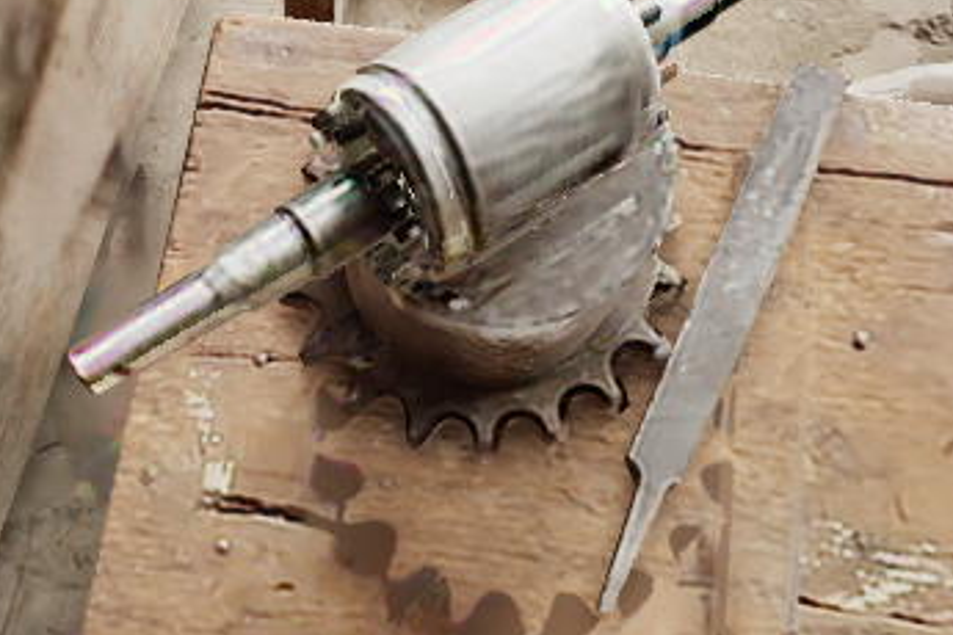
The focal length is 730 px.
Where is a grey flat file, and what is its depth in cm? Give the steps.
Position in the image: (777, 194)
Opposite edges: (596, 600), (828, 72)
Size in pixels = √((828 - 596)² + (600 - 72)²) = 577 px
Physical size ≈ 22.4 cm
Distance from the camera = focal length · physical size / size in pixels = 730 · 22.4 / 577 = 28.3 cm
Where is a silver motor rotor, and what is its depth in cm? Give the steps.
Position in the image: (504, 117)
Opposite edges: (365, 63), (482, 259)
Size in pixels = √((482 - 365)² + (259 - 63)²) = 228 px
Physical size ≈ 5.1 cm
Distance from the camera = focal length · physical size / size in pixels = 730 · 5.1 / 228 = 16.3 cm
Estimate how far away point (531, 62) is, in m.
0.155
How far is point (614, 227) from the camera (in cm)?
20.4
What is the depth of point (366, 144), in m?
0.187
